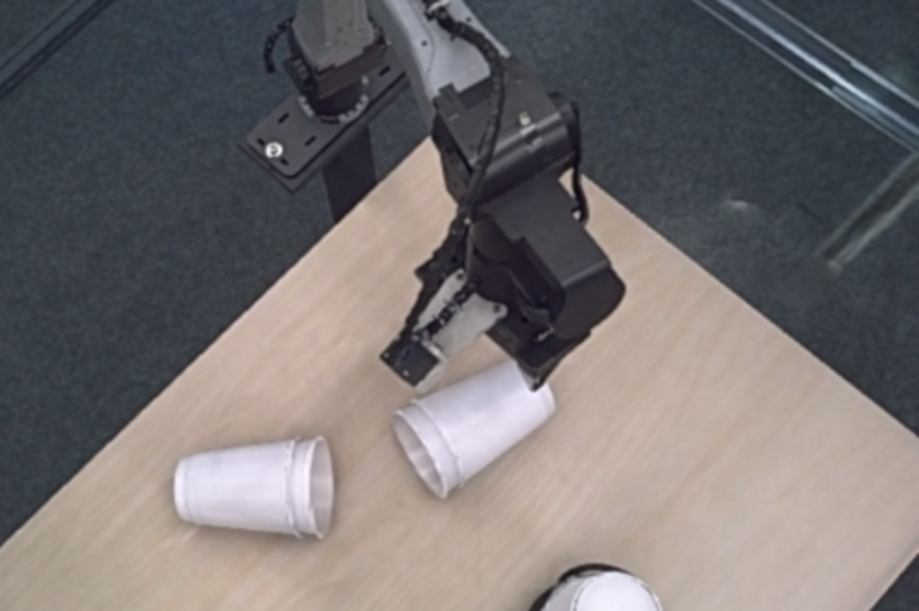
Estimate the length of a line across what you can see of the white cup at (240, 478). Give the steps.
Actual size ≈ 7.1 cm
Opposite edges: (240, 447), (240, 527)
Apparent size = 527 - 447 = 80 px
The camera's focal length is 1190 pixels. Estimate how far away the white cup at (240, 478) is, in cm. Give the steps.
Distance = focal length * actual size / apparent size = 1190 * 7.1 / 80 = 105.6 cm
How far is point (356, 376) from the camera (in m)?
1.143
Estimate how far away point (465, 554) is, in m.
1.074
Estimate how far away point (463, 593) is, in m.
1.062
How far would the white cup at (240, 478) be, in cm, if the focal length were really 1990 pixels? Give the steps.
Distance = focal length * actual size / apparent size = 1990 * 7.1 / 80 = 176.6 cm
